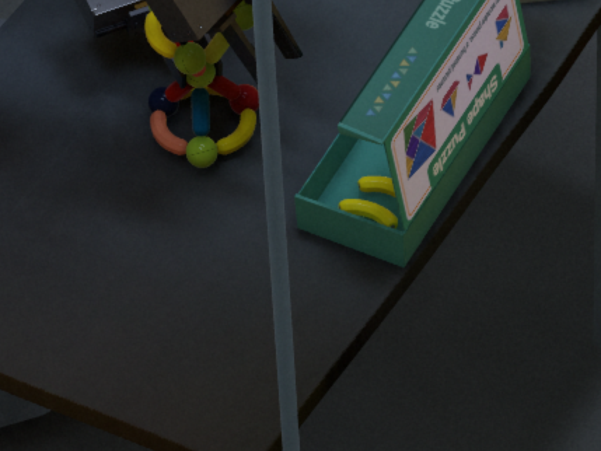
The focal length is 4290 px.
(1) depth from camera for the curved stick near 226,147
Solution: The camera is separated from the curved stick near 226,147 by 460 cm.
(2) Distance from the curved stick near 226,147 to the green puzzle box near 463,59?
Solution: The green puzzle box near 463,59 and the curved stick near 226,147 are 28 cm apart.
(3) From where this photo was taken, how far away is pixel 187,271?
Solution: The picture puts pixel 187,271 at a depth of 451 cm.
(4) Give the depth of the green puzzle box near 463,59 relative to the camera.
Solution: Seen from the camera, the green puzzle box near 463,59 lies at a depth of 450 cm.
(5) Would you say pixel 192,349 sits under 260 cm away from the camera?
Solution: No
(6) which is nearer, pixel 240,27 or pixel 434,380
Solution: Of pixel 240,27 and pixel 434,380, the lower depth value goes to pixel 240,27.
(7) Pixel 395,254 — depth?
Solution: Relative to the camera, pixel 395,254 sits at a depth of 449 cm.
